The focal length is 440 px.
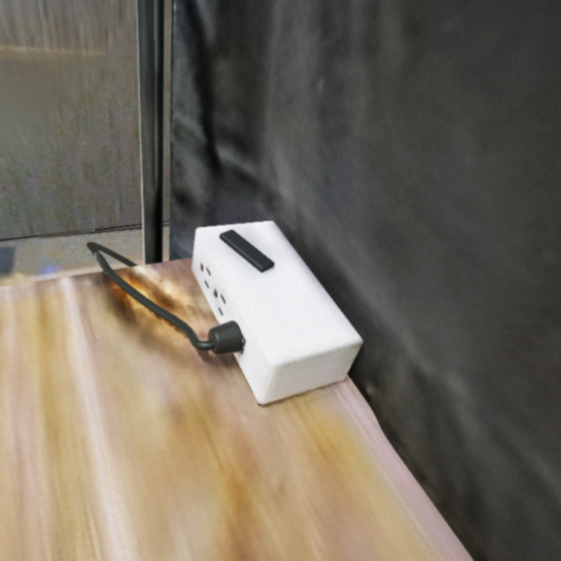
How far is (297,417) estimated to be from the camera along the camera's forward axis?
0.943 ft

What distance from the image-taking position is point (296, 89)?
283 millimetres

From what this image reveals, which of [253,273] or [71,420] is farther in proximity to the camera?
[253,273]

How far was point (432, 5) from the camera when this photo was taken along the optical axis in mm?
180

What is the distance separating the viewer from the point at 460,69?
6.94 inches

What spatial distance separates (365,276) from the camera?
0.27 metres

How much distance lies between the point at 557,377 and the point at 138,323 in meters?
0.26

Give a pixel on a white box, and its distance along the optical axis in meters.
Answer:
(298, 321), 0.289 meters

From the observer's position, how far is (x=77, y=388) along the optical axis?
273 millimetres

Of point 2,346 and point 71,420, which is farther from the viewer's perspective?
point 2,346

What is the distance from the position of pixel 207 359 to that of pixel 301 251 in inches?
4.32

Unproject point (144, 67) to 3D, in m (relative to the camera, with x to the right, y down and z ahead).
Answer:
(-0.117, -0.183, 0.380)

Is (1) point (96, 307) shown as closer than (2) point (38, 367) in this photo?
No

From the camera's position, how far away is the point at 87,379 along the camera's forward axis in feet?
0.92

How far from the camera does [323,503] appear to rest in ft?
0.82

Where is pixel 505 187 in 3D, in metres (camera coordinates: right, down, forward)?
(0.087, -0.036, 0.171)

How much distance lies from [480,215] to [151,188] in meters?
0.35

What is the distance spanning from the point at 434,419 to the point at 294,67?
228 millimetres

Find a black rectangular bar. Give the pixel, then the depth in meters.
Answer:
(235, 244), 0.328 meters
